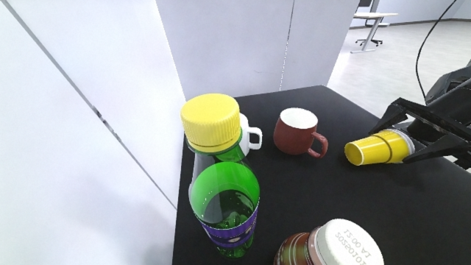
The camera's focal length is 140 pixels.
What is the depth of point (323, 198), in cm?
27.2
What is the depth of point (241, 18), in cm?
44.6
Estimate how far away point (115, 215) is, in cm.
12.8
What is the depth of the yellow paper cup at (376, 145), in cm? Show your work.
Actual span ≈ 6.2 cm
Endpoints: (376, 133), (378, 162)
Span in the image = √((378 - 376)² + (162 - 133)²) = 29 px
Distance = focal length · actual span / span in the image = 140 · 6.2 / 29 = 29.9 cm
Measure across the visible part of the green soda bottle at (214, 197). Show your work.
Actual span ≈ 5.4 cm
Endpoints: (189, 202), (259, 189)
Span in the image = √((259 - 189)² + (202 - 189)²) = 71 px
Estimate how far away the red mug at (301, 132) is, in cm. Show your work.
Actual span ≈ 10.8 cm
Endpoints: (298, 154), (305, 109)
Span in the image = √((305 - 298)² + (154 - 109)²) = 46 px
Distance = focal length · actual span / span in the image = 140 · 10.8 / 46 = 32.9 cm
